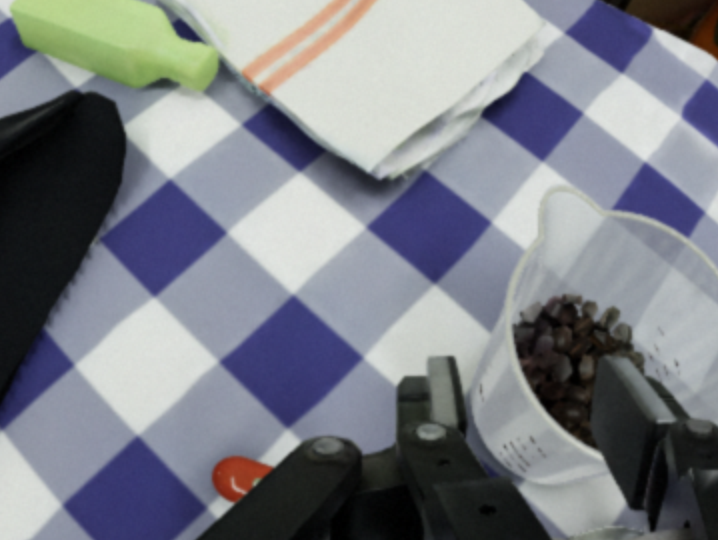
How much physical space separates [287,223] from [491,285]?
93 millimetres

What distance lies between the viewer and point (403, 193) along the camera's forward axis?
12.23 inches

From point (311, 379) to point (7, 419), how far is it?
5.03 inches

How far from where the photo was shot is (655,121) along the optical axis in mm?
343

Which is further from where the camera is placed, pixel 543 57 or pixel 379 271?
pixel 543 57

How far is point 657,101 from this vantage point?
35.0cm

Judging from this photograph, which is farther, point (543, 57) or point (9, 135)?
point (543, 57)

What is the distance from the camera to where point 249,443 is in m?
0.26

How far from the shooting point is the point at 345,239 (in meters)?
0.30

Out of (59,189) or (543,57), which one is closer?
(59,189)

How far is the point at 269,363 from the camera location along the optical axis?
0.891 feet

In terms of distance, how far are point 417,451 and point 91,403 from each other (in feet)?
0.61

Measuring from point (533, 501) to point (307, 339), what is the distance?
11.2 centimetres

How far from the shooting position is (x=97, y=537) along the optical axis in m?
0.24

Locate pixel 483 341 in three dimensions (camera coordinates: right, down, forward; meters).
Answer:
(0.052, 0.030, 0.282)

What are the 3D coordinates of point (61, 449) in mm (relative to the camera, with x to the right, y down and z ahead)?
(-118, 71, 249)

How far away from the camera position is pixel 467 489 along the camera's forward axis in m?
0.10
